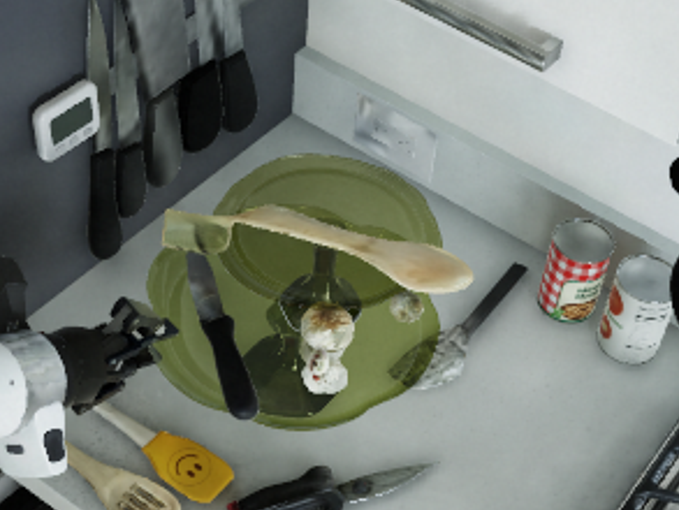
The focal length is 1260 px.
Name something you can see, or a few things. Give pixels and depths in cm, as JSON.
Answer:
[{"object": "white can", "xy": [624, 332], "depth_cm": 142.8}, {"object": "glass stand", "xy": [325, 186], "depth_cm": 130.6}, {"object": "knife", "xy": [195, 84], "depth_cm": 147.2}]

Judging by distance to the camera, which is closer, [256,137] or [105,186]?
[105,186]

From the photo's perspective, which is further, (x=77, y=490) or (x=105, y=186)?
(x=105, y=186)

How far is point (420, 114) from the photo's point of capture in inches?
62.67

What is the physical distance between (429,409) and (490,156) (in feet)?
1.111

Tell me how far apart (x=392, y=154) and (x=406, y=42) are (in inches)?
6.31

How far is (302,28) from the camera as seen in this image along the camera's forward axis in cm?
164.4

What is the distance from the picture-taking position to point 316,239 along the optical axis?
4.051 ft

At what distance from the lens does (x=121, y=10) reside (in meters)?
1.311

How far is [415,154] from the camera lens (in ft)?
5.324

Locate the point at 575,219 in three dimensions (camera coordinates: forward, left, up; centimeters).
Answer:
(146.7, -27.7, 4.2)

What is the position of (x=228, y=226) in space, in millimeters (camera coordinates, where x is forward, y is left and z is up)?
(1239, 108, 28)

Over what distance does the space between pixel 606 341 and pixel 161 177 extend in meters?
0.559

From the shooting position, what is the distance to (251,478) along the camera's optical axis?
4.339 ft

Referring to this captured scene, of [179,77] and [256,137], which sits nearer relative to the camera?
[179,77]

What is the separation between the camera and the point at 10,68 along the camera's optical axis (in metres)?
1.228

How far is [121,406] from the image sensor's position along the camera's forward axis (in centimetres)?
137.6

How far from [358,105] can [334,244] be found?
449 mm
